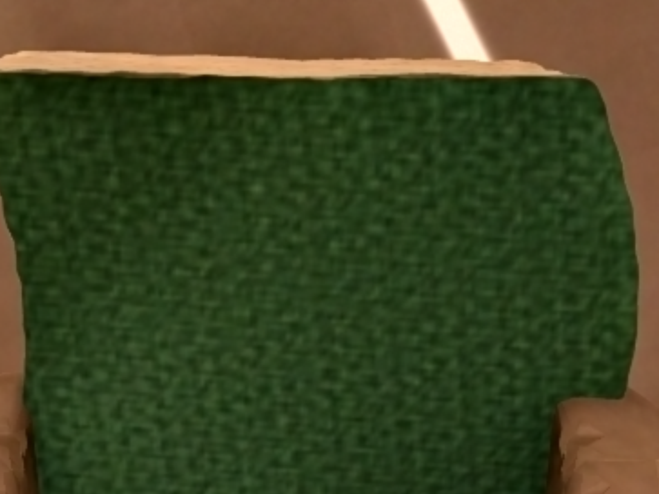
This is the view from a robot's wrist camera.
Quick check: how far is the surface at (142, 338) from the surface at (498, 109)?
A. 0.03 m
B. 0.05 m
B
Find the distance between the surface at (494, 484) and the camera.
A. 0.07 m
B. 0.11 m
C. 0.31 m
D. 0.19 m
B
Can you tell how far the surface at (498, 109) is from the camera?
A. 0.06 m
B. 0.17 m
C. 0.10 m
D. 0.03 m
C
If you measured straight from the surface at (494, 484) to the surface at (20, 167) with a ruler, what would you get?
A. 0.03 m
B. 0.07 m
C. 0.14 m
B
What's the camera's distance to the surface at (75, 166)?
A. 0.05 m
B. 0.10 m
B
